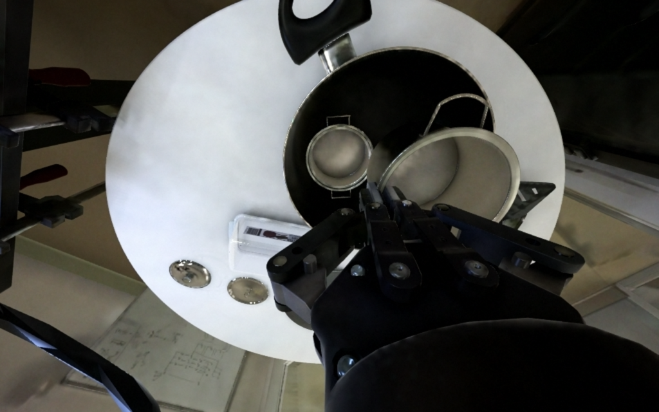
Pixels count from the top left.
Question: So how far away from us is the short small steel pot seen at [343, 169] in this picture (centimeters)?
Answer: approximately 35.0 centimeters

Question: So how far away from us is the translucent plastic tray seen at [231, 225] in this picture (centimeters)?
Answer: approximately 39.1 centimeters

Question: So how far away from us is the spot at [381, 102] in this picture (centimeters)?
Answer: approximately 30.1 centimeters

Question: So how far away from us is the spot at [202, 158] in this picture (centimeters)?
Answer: approximately 34.5 centimeters

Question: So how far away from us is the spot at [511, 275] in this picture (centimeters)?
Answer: approximately 7.6 centimeters

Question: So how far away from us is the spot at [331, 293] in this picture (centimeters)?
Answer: approximately 7.3 centimeters

